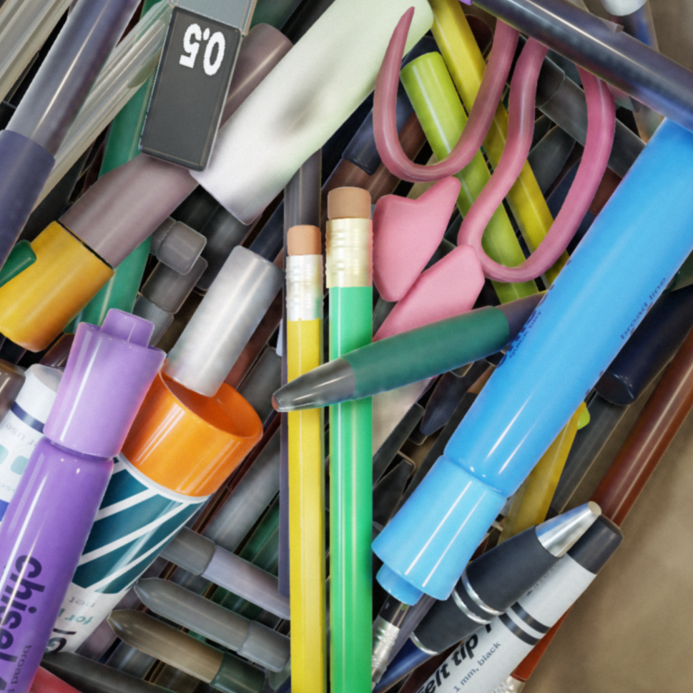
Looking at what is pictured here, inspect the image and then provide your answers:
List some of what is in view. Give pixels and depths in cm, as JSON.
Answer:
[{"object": "pink scissors", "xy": [425, 219], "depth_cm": 15.2}, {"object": "green pencil", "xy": [350, 634], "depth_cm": 14.6}]

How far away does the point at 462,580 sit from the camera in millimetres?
153

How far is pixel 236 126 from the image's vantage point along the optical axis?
149 mm

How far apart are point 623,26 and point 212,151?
81mm

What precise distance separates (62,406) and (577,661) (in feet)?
0.409

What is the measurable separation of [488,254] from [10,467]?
0.112 metres

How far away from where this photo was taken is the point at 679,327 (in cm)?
17.6

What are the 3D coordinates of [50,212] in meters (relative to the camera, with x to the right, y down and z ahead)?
(-0.064, -0.029, 0.156)

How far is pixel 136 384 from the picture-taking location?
0.136m

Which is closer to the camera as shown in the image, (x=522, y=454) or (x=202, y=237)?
(x=522, y=454)

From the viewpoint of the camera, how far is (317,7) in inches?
6.79

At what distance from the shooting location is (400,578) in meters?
0.141

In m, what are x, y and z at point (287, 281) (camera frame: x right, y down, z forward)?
(-0.012, -0.013, 0.151)

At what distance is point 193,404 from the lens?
16.3cm

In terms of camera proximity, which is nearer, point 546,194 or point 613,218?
point 613,218

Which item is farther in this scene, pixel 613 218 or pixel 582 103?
pixel 582 103

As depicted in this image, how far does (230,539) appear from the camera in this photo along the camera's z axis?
0.175 m

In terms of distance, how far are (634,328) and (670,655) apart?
64mm
